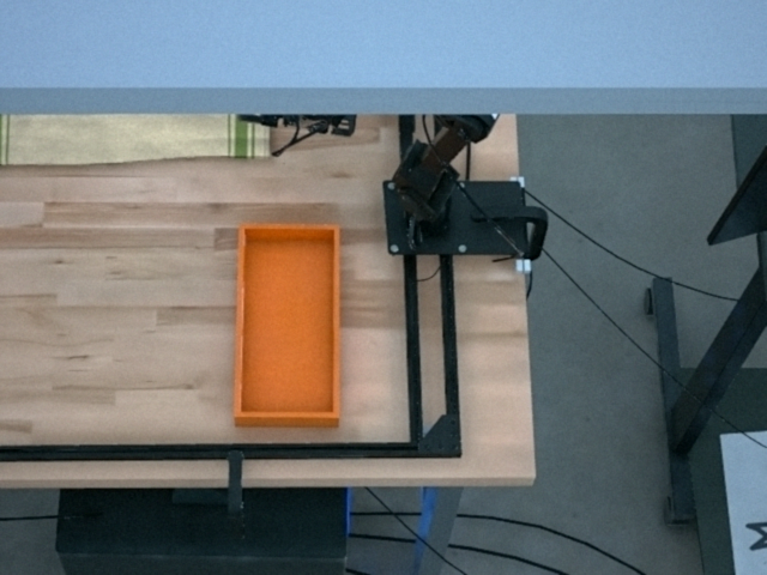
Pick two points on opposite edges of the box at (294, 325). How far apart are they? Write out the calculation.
Actual span ≈ 15.2 cm
Edges: (236, 325), (339, 325)
Span in the image = 339 - 236 = 103 px
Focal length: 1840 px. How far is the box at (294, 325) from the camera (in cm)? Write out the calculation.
Depth = focal length * actual span / span in the image = 1840 * 15.2 / 103 = 271.5 cm
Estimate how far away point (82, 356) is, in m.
2.725
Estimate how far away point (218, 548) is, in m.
2.956
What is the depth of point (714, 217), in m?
3.816
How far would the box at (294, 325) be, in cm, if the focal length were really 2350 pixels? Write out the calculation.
Depth = focal length * actual span / span in the image = 2350 * 15.2 / 103 = 346.8 cm
